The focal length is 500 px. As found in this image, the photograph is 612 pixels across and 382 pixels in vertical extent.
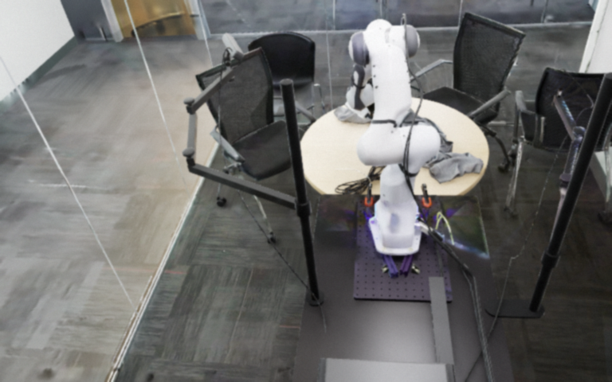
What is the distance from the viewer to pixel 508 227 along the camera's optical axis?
3.021m

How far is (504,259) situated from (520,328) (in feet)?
1.472

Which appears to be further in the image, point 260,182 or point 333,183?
point 260,182

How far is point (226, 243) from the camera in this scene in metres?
3.135

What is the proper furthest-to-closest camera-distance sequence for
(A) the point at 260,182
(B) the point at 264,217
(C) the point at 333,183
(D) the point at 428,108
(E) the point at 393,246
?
(A) the point at 260,182
(B) the point at 264,217
(D) the point at 428,108
(C) the point at 333,183
(E) the point at 393,246

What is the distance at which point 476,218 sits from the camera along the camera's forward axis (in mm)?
1806

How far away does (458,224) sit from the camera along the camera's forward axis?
1794 millimetres

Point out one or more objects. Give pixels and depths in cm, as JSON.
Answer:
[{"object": "chair", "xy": [472, 94], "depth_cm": 330.5}, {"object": "black coiled cable", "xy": [370, 176], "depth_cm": 228.4}]

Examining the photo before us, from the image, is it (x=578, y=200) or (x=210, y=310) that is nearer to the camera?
(x=210, y=310)

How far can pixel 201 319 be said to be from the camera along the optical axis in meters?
2.722

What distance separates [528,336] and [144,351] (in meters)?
1.935

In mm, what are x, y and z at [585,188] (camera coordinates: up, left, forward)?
(18, -1783, 3213)

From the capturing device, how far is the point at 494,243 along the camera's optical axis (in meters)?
2.933

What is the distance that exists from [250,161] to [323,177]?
27.13 inches

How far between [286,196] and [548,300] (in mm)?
1892

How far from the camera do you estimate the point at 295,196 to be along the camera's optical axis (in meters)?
3.416

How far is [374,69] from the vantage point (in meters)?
1.497

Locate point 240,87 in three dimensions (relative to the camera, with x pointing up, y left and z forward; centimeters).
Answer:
(61.6, 39.2, 300.3)
